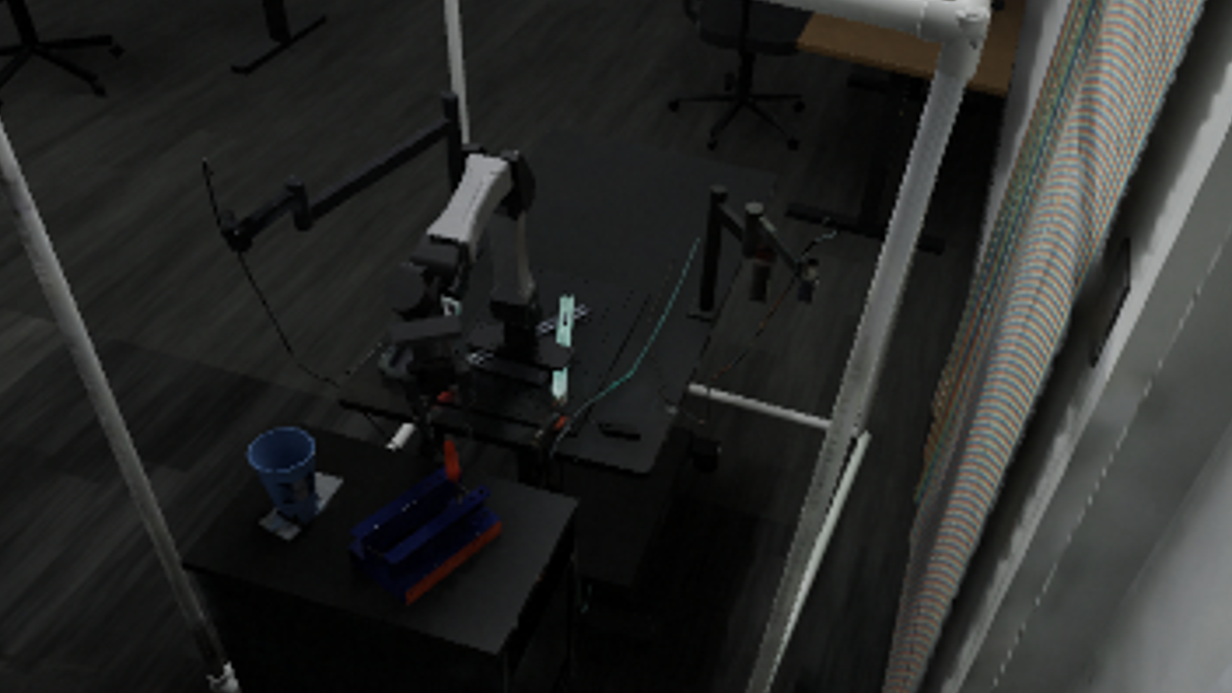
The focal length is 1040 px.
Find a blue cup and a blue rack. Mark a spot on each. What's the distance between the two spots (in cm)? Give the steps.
Blue cup: pixel (274, 453), depth ≈ 155.9 cm
Blue rack: pixel (407, 551), depth ≈ 147.7 cm
Offset in the image plane ≈ 26.6 cm
Depth offset = 155.9 - 147.7 = 8.2 cm
Distance = √(offset in the image plane² + depth offset²) = √(26.6² + 8.2²) = 27.8 cm
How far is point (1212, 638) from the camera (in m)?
1.020
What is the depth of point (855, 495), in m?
3.127
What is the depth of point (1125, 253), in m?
1.256
